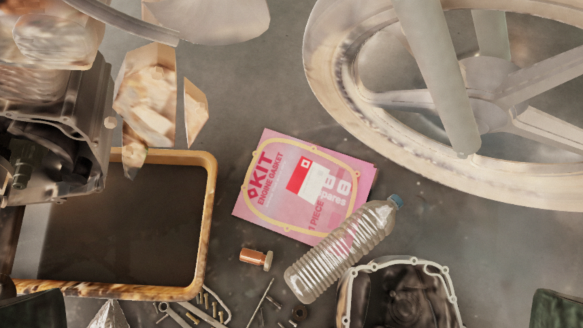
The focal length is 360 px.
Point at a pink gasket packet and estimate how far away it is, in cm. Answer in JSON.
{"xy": [305, 177], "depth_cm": 80.4}
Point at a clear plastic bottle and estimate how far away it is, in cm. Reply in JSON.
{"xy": [301, 279], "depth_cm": 67.1}
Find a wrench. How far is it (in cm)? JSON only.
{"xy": [178, 318], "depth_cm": 71.2}
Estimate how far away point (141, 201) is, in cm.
75.2
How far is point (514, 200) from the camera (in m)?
0.679
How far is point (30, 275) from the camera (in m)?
0.703
